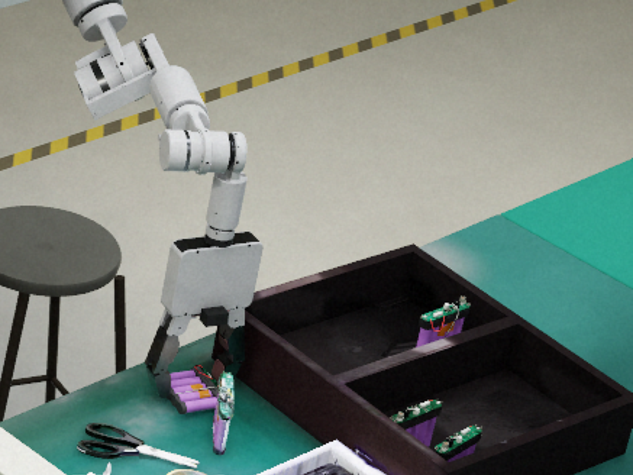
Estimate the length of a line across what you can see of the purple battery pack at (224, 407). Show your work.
Real size ≈ 14.3 cm
Edge pixels: (218, 454), (229, 372)
Size in the image = √((229 - 218)² + (454 - 372)²) = 83 px
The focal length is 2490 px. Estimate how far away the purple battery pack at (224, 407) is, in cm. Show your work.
Distance from the camera = focal length · real size / size in the image = 2490 · 14.3 / 83 = 429.0 cm
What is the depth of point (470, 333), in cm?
427.5
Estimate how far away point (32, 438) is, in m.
4.024
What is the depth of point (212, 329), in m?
5.847
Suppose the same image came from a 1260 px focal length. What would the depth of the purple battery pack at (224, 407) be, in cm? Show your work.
Distance from the camera = focal length · real size / size in the image = 1260 · 14.3 / 83 = 217.1 cm
